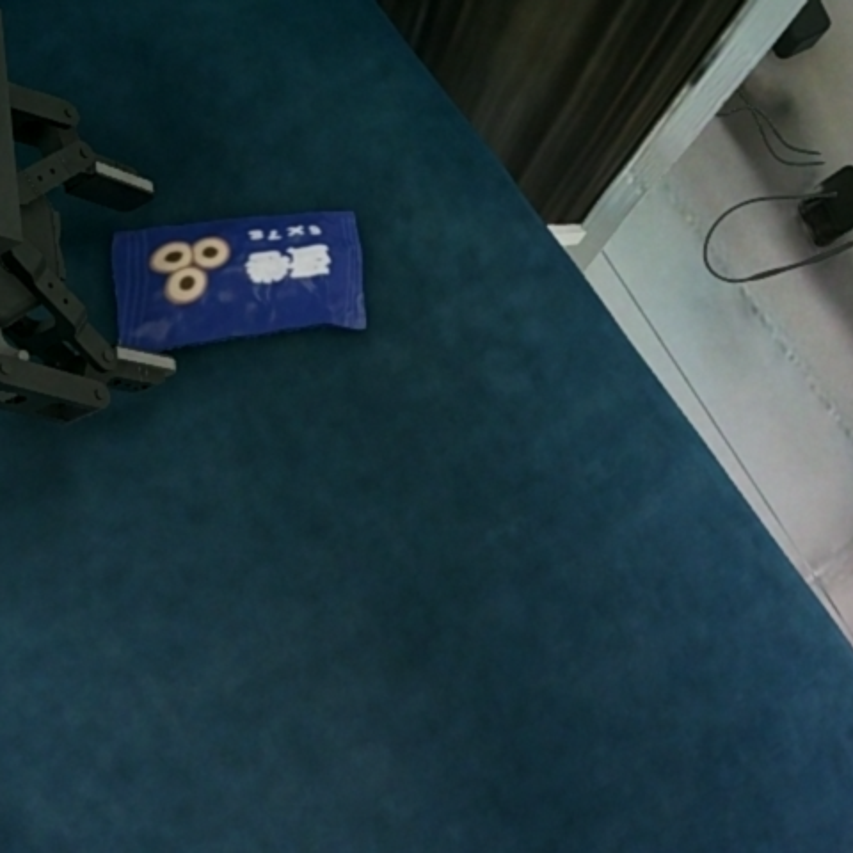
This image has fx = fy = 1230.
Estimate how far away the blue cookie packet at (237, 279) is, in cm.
61.0
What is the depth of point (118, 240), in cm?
60.7
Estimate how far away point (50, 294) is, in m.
0.50
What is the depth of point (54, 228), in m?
0.52
